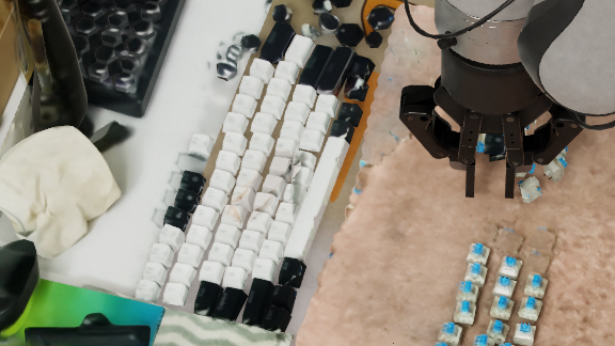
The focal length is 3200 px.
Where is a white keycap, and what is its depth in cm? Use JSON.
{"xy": [330, 173], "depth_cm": 239.5}
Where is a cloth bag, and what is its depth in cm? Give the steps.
Location: (47, 189)
Edges: (9, 219), (102, 155)
Size in the image = √((102 - 9)² + (219 - 155)²) = 113 px
Physical size ≈ 8.2 cm
Depth = focal length × physical size / size in the image = 3200 × 8.2 / 113 = 232.2 cm
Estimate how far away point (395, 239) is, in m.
2.363
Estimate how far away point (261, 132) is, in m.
2.422
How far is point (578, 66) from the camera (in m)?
2.042
